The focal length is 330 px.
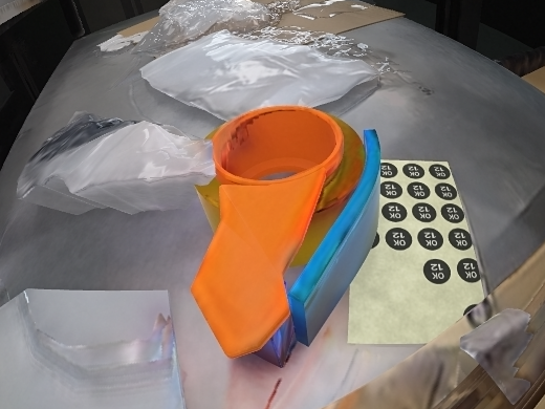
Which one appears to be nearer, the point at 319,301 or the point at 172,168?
the point at 319,301

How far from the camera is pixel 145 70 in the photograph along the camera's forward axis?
0.423 meters

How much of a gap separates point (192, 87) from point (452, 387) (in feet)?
1.181

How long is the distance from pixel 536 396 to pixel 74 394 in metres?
0.232

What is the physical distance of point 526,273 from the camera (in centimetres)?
17.3

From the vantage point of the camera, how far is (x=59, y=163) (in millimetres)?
225

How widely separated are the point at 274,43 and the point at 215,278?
1.176 ft

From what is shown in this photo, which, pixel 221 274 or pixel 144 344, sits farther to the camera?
pixel 144 344

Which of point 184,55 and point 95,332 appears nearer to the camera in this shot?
point 95,332

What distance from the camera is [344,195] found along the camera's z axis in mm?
172

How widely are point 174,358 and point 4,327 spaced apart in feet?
0.492

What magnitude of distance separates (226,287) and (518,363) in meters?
0.144

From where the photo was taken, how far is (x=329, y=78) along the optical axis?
329mm

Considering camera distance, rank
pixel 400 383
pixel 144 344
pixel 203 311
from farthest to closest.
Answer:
pixel 144 344
pixel 400 383
pixel 203 311

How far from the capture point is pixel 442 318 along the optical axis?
168mm

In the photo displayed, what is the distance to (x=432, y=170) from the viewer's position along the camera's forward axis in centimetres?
24.8

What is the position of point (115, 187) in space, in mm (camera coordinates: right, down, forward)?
(-94, -10, 184)

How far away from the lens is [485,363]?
0.399 feet

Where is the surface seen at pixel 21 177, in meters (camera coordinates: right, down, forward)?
(-0.229, -0.024, 0.243)

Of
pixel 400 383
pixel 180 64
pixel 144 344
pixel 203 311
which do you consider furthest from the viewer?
pixel 180 64

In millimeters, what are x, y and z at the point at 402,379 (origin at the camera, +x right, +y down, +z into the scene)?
(69, 90, 147)

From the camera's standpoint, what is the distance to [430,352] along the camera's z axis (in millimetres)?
154

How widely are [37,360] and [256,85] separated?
12.36 inches
